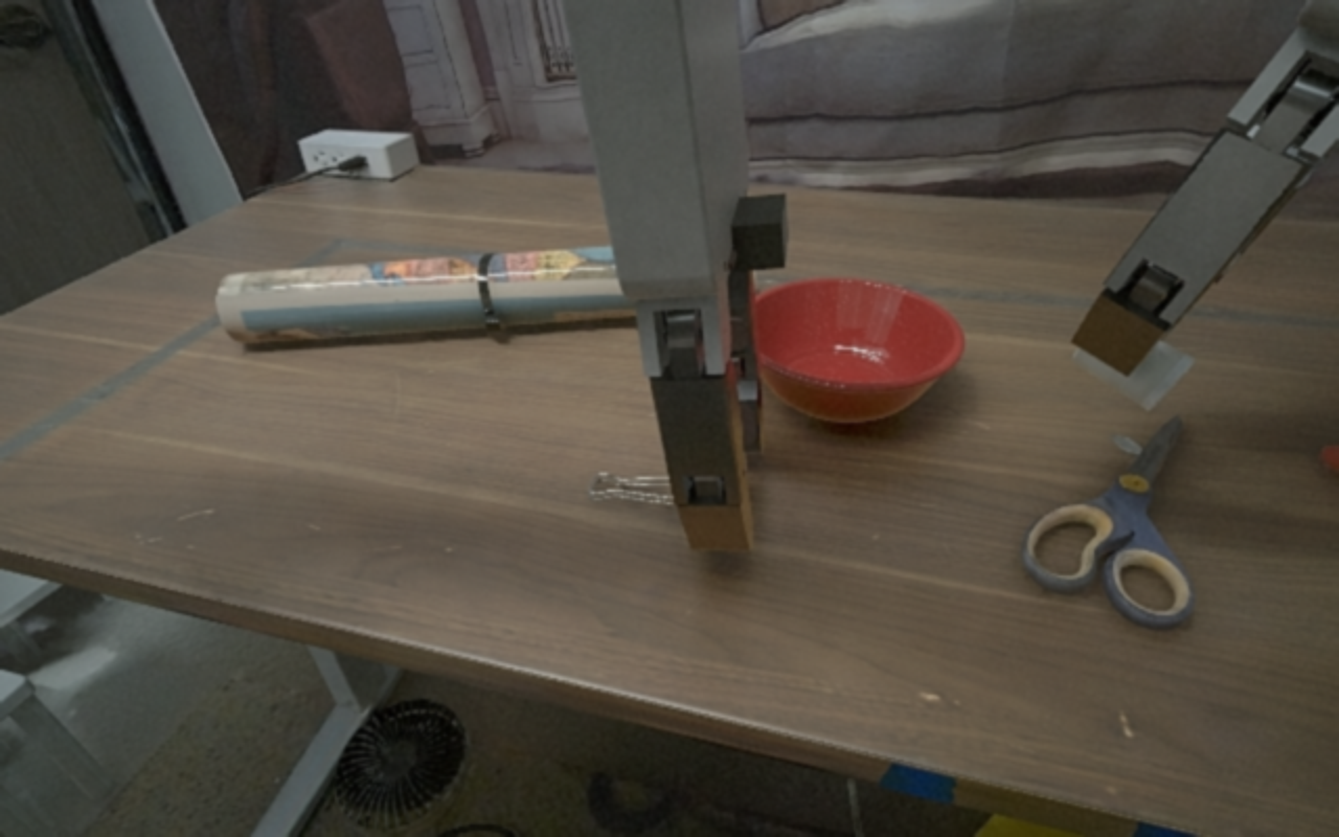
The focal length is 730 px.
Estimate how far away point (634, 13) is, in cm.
23.6
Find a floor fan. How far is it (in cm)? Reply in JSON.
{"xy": [379, 792], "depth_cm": 111.4}
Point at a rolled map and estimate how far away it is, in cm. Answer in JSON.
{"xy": [260, 308], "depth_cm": 60.7}
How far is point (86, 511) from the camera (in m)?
0.472
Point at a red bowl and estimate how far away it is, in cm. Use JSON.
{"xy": [806, 360], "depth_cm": 58.9}
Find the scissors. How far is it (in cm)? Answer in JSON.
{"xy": [1120, 524], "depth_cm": 41.7}
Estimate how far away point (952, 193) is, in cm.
88.3
